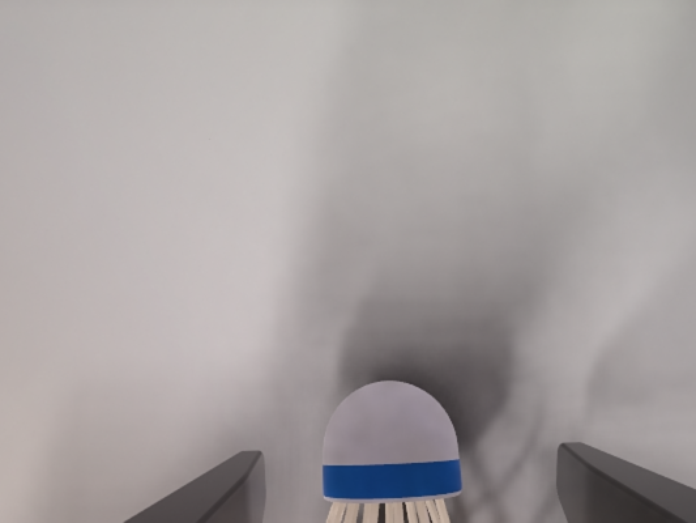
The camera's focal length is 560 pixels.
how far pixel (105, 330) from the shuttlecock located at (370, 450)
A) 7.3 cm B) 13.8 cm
A
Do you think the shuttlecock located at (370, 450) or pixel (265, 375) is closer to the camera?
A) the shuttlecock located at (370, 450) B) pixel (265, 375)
A
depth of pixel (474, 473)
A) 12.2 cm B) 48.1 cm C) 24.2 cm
A
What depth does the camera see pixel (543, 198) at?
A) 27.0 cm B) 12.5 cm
B
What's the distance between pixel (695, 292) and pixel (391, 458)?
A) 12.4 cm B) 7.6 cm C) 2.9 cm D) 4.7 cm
B
